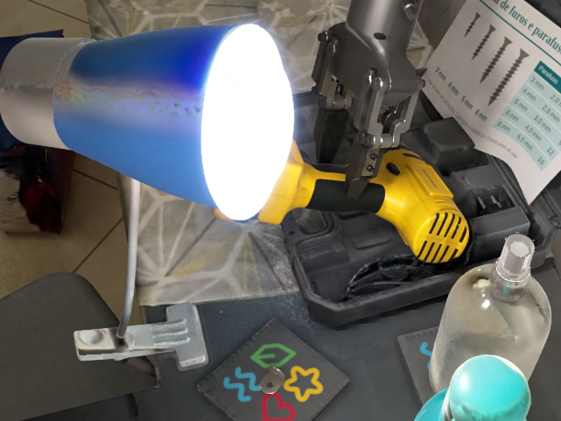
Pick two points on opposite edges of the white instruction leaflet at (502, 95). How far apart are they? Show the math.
Real span ≈ 13.5 cm
Opposite edges: (468, 135), (560, 28)
Span in pixels = √((560 − 468)² + (135 − 28)²) = 141 px
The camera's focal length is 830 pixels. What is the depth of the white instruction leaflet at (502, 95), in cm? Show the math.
Distance from the camera = focal length × real span ÷ span in pixels = 830 × 13.5 ÷ 141 = 79.5 cm
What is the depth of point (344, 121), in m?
0.655
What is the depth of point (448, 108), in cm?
83.8
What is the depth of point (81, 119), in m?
0.395
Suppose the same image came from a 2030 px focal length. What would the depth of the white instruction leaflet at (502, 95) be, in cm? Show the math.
Distance from the camera = focal length × real span ÷ span in pixels = 2030 × 13.5 ÷ 141 = 194.4 cm
